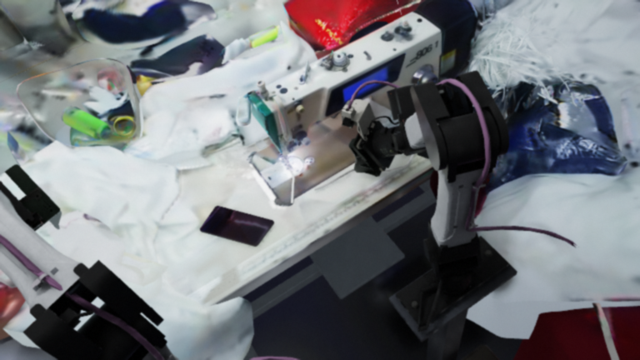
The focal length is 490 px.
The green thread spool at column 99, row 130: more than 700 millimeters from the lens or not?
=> yes
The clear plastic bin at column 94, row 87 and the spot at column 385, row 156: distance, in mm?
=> 787
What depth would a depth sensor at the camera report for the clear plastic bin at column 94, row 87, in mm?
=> 1266
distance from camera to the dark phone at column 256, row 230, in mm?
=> 1057
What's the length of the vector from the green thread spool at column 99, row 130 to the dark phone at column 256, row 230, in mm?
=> 484
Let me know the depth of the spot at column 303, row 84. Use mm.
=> 996
